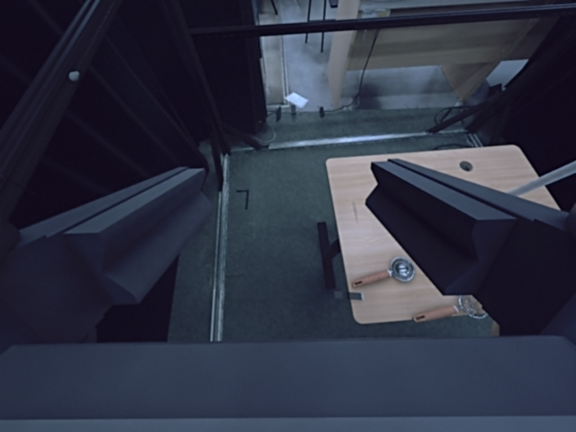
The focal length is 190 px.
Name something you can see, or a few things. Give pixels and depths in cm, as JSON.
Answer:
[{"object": "mesh strainer", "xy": [432, 315], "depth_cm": 55.6}, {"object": "brown-handled kitchen utensil", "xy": [399, 266], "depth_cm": 62.7}]

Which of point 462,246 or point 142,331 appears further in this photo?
point 142,331

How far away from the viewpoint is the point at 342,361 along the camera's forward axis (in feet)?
0.053

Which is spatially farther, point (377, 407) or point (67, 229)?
point (67, 229)

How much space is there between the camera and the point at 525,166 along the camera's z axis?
763 mm

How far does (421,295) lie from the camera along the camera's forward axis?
1.955 feet

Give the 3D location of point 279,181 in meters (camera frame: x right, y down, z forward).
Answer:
(-0.069, -0.272, 1.529)

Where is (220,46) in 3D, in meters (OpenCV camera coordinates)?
(-0.354, -0.884, 1.016)

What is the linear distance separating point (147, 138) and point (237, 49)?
67.0 cm

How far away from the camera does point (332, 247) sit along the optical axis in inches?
37.72

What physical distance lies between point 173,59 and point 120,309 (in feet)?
4.031

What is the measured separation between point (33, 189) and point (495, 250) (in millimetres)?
855

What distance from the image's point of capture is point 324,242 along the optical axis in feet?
4.283

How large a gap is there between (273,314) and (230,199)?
85.0 cm

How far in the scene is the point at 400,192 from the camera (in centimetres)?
6.7

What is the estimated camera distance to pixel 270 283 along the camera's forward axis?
4.087 feet

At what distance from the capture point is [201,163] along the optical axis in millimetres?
1444

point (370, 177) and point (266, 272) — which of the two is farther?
point (266, 272)
